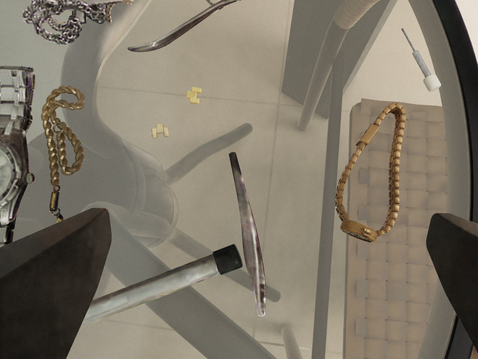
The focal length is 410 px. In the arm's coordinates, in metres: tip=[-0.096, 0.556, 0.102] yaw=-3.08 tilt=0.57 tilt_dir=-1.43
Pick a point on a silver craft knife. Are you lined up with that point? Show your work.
Silver craft knife: pixel (218, 263)
Spot straight below the gripper: (263, 239)
Gap right in the image: about -0.026 m
Gap up in the image: about -0.014 m
Image right, in the arm's axes = (cos(yaw), sin(yaw)) = (cos(-3.08), sin(-3.08)) = (-0.998, -0.062)
Image up, in the arm's axes = (-sin(yaw), cos(yaw)) = (0.062, -0.998)
Move = gap right * image right + gap up * image up = -0.026 * (-0.998, -0.062) + (-0.014) * (0.062, -0.998) = (0.025, 0.016) m
New position = tip + move = (-0.096, 0.556) + (0.025, 0.016) = (-0.071, 0.572) m
Distance to move = sqrt(0.025^2 + 0.016^2) = 0.030 m
Lined up (within 0.02 m)? 0.030 >= 0.02, so no
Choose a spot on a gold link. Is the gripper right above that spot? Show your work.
Gold link: pixel (158, 131)
Spot straight below the gripper: (263, 239)
Gap right in the image: about -0.067 m
Gap up in the image: about 0.067 m
Image right, in the arm's axes = (cos(yaw), sin(yaw)) = (cos(-3.08), sin(-3.08)) = (-0.998, -0.062)
Image up, in the arm's axes = (-sin(yaw), cos(yaw)) = (0.062, -0.998)
Move = gap right * image right + gap up * image up = -0.067 * (-0.998, -0.062) + 0.067 * (0.062, -0.998) = (0.071, -0.063) m
New position = tip + move = (-0.096, 0.556) + (0.071, -0.063) = (-0.025, 0.493) m
Distance to move = sqrt(0.071^2 + (-0.063)^2) = 0.095 m
Lined up (within 0.02 m)? 0.095 >= 0.02, so no
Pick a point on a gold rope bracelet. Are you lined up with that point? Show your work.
Gold rope bracelet: pixel (52, 207)
Spot straight below the gripper: (263, 239)
Gap right in the image: about -0.130 m
Gap up in the image: about 0.018 m
Image right, in the arm's axes = (cos(yaw), sin(yaw)) = (cos(-3.08), sin(-3.08)) = (-0.998, -0.062)
Image up, in the arm's axes = (-sin(yaw), cos(yaw)) = (0.062, -0.998)
Move = gap right * image right + gap up * image up = -0.130 * (-0.998, -0.062) + 0.018 * (0.062, -0.998) = (0.131, -0.010) m
New position = tip + move = (-0.096, 0.556) + (0.131, -0.010) = (0.035, 0.546) m
Distance to move = sqrt(0.131^2 + (-0.010)^2) = 0.131 m
Lined up (within 0.02 m)? 0.131 >= 0.02, so no
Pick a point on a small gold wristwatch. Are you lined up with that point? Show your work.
Small gold wristwatch: pixel (371, 130)
Spot straight below the gripper: (263, 239)
Gap right in the image: about 0.063 m
Gap up in the image: about 0.064 m
Image right, in the arm's axes = (cos(yaw), sin(yaw)) = (cos(-3.08), sin(-3.08)) = (-0.998, -0.062)
Image up, in the arm's axes = (-sin(yaw), cos(yaw)) = (0.062, -0.998)
Move = gap right * image right + gap up * image up = 0.063 * (-0.998, -0.062) + 0.064 * (0.062, -0.998) = (-0.059, -0.068) m
New position = tip + move = (-0.096, 0.556) + (-0.059, -0.068) = (-0.155, 0.488) m
Distance to move = sqrt((-0.059)^2 + (-0.068)^2) = 0.090 m
Lined up (within 0.02 m)? 0.090 >= 0.02, so no
